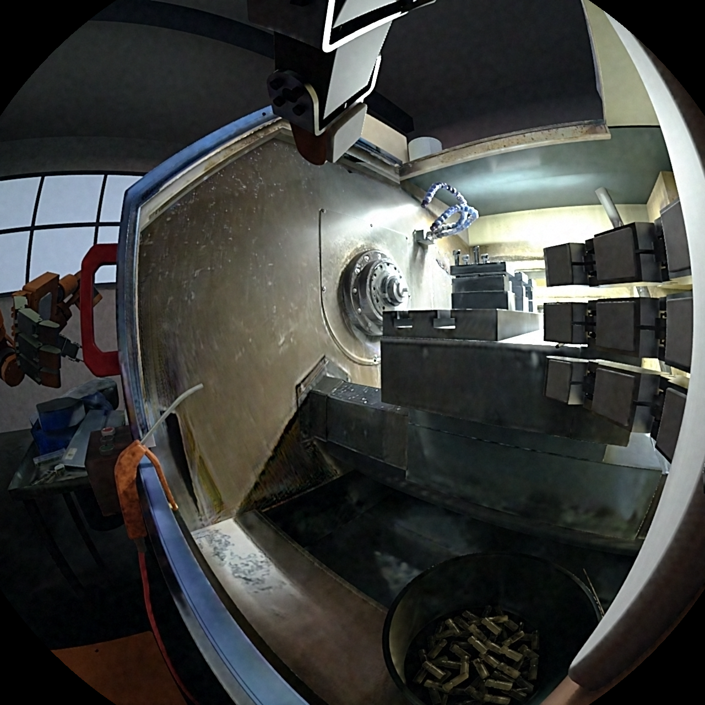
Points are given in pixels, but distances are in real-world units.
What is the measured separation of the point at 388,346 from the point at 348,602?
32.7 cm

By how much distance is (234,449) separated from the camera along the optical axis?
44.7 cm

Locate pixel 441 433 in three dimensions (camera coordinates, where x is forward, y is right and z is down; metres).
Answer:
(0.357, 0.115, 0.104)

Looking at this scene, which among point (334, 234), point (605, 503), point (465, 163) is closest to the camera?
point (605, 503)

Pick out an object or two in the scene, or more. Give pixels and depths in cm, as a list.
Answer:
- red air hose [147, 596]: 24.6 cm
- sliding door [101, 368]: 29.8 cm
- orange air blow gun [131, 521]: 24.3 cm
- steel lathe chuck [375, 291]: 59.4 cm
- slotted machine table [521, 322]: 31.0 cm

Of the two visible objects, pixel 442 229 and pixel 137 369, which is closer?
pixel 137 369

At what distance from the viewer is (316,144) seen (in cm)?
9.4

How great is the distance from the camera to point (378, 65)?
0.07 m

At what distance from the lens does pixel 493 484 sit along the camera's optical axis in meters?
0.31

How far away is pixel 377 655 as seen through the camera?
19.1 cm

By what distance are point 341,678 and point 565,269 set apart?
409 millimetres

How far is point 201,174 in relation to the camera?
345 millimetres

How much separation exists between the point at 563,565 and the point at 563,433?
52.8 cm

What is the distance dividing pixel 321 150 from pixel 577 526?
0.41 metres

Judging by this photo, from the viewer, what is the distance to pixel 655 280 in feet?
0.28

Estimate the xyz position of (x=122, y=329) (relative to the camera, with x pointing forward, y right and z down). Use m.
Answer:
(0.280, -0.281, -0.029)

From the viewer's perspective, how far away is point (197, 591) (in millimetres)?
122

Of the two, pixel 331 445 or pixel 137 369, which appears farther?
pixel 331 445
